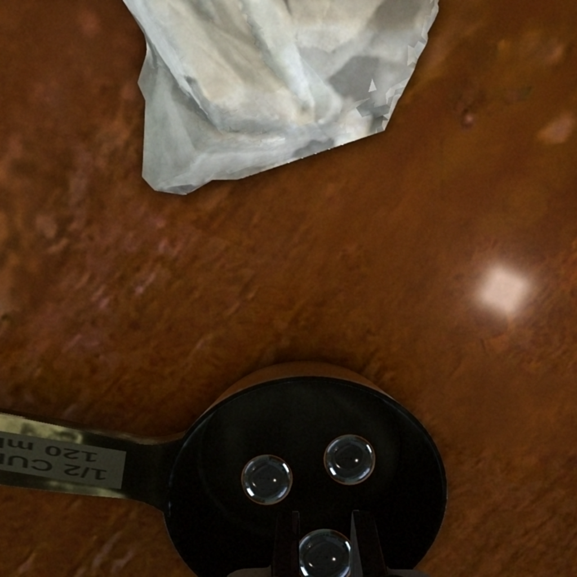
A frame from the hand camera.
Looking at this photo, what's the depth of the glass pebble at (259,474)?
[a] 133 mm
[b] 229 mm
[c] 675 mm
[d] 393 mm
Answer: [b]
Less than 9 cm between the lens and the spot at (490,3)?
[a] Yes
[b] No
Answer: [b]
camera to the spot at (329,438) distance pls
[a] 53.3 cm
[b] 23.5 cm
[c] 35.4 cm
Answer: [b]
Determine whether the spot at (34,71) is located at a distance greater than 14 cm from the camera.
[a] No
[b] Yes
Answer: [b]
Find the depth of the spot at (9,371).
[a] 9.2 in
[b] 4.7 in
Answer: [a]
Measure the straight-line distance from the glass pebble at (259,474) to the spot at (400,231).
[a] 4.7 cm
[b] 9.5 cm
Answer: [b]
